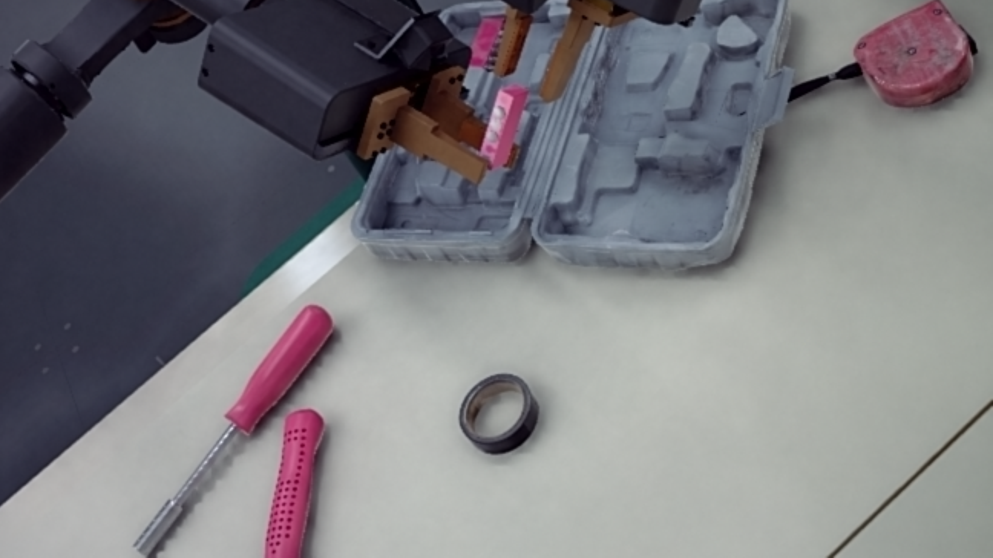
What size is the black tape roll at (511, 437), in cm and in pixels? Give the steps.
Real span ≈ 4.3 cm
Edge pixels: (471, 442), (527, 386)
Span in the image = √((527 - 471)² + (442 - 386)²) = 79 px
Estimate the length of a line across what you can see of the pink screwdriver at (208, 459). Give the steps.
Real span ≈ 17.4 cm
Edge pixels: (138, 551), (325, 309)
Span in the image = √((325 - 138)² + (551 - 309)²) = 306 px
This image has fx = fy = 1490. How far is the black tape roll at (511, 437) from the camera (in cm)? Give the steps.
Distance = focal length · real span / span in the image = 1490 · 4.3 / 79 = 81.1 cm
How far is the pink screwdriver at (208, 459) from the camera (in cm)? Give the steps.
Distance = focal length · real span / span in the image = 1490 · 17.4 / 306 = 84.7 cm
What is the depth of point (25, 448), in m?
2.053
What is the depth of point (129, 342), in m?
2.099
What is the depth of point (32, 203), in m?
2.411
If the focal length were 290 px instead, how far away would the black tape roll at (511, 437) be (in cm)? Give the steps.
Distance = focal length · real span / span in the image = 290 · 4.3 / 79 = 15.8 cm
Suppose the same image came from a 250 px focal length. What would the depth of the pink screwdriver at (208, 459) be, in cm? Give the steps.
Distance = focal length · real span / span in the image = 250 · 17.4 / 306 = 14.2 cm
